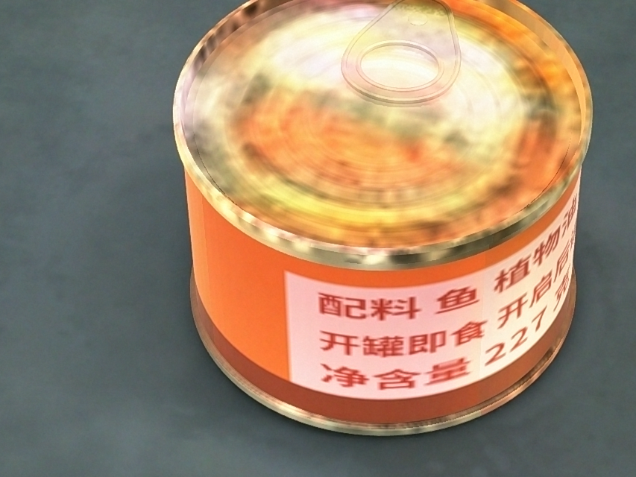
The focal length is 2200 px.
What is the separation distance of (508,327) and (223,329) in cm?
5.9

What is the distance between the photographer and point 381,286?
1.371 ft

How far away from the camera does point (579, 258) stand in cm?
48.3

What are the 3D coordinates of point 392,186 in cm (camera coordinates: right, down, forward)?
(1.4, -1.0, 42.7)

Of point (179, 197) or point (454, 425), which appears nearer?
point (454, 425)

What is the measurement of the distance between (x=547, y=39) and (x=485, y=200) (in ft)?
0.154

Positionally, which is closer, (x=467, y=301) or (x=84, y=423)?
(x=467, y=301)

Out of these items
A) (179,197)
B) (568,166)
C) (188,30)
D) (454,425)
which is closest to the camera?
(568,166)

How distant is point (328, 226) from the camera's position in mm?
419

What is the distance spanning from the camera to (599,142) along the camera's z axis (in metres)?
0.508

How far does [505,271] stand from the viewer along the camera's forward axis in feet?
1.397

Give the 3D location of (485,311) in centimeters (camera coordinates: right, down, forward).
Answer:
(3.3, 1.4, 43.1)

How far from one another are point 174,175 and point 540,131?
0.103m

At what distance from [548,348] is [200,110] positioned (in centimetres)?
8.8

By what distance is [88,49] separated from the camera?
53.4cm

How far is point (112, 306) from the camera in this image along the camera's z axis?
477mm

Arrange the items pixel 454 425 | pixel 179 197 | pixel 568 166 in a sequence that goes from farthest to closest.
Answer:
pixel 179 197, pixel 454 425, pixel 568 166

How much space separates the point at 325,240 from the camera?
0.418 meters

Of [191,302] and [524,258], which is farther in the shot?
[191,302]

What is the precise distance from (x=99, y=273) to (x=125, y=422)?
4.3 cm

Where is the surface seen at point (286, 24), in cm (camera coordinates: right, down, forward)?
(-0.7, -4.5, 46.0)

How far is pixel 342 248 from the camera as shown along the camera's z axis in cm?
41.1

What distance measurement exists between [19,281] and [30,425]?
4.1 centimetres
